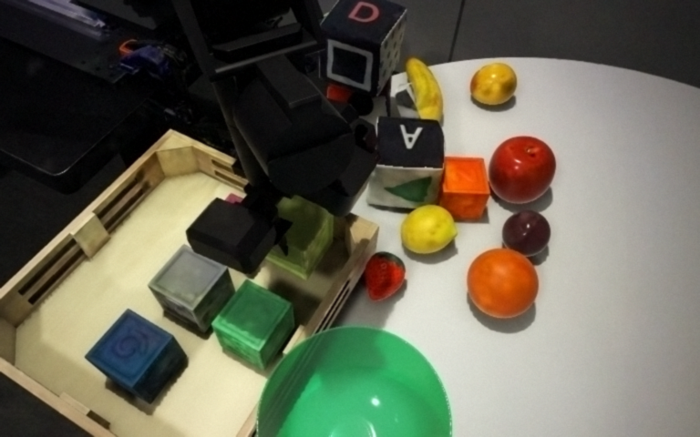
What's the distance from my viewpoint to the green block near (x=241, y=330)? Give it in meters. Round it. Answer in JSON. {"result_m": 0.47}
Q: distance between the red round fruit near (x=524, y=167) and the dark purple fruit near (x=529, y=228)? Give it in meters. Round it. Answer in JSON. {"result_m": 0.07}
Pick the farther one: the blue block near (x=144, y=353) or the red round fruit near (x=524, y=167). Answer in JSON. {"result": "red round fruit"}
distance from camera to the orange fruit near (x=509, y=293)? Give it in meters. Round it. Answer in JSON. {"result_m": 0.49}
